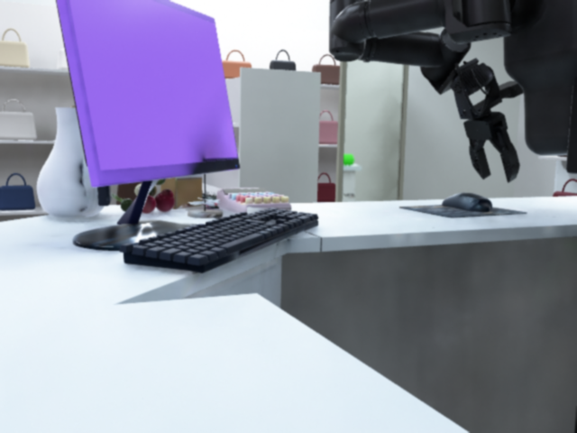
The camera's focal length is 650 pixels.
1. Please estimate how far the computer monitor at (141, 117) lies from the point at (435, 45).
0.79 m.
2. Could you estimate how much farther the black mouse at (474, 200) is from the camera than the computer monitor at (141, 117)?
0.54 m.
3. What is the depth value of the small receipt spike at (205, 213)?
1.27 m.
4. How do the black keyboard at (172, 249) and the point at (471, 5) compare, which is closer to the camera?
The black keyboard at (172, 249).
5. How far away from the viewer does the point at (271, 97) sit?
2.99 m.
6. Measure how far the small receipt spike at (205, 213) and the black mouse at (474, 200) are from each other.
0.61 m.
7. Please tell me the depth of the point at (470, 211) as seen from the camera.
1.46 m.
